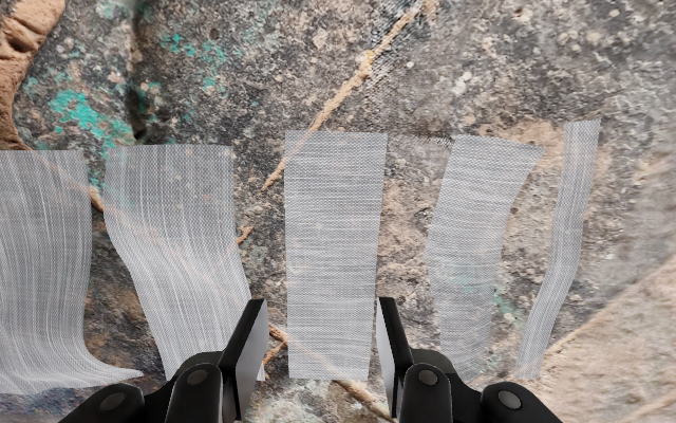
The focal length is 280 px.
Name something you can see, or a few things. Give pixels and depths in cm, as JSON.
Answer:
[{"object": "narrow gray mesh strip", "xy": [575, 160], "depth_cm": 28.1}, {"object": "gray mesh band", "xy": [344, 243], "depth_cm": 30.2}, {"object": "gray mesh offcut", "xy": [466, 226], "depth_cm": 29.2}]

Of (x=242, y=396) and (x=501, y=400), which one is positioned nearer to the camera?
(x=501, y=400)

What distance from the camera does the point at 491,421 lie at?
0.068 metres

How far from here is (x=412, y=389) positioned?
72mm

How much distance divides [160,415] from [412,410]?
0.209ft

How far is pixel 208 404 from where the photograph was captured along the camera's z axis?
0.068 meters

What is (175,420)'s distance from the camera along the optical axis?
0.064 m

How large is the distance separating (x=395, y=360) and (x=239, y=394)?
0.049 m

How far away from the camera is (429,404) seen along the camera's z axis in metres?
0.068

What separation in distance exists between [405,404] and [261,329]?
6.4 cm

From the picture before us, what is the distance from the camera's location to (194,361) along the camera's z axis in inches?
3.51

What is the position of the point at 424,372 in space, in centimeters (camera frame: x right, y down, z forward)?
(2.3, 4.4, 7.7)

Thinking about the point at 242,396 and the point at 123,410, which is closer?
the point at 123,410

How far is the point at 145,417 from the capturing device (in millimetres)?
72

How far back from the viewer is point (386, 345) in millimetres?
98

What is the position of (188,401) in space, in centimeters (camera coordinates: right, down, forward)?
(-3.7, 4.6, 6.9)

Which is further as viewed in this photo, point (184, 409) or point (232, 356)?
point (232, 356)
